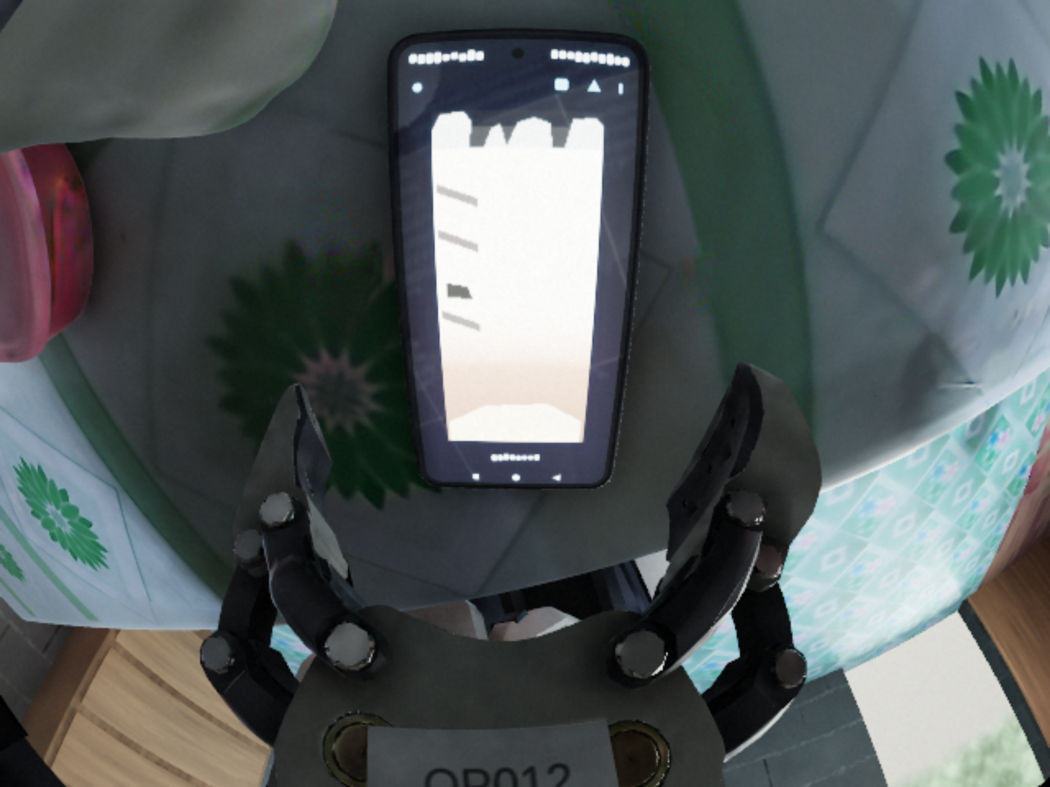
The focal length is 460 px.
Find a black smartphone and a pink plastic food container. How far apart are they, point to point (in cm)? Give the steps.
Black smartphone: pixel (524, 386), depth ≈ 15.7 cm
Pink plastic food container: pixel (77, 250), depth ≈ 12.3 cm
Offset across the image ≈ 19.8 cm
Depth offset = 15.7 - 12.3 = 3.4 cm
Distance = sqrt(offset across the image^2 + depth offset^2) = sqrt(19.8^2 + 3.4^2) = 20.1 cm
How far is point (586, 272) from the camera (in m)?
0.14
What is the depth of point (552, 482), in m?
0.18
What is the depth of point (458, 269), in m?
0.14
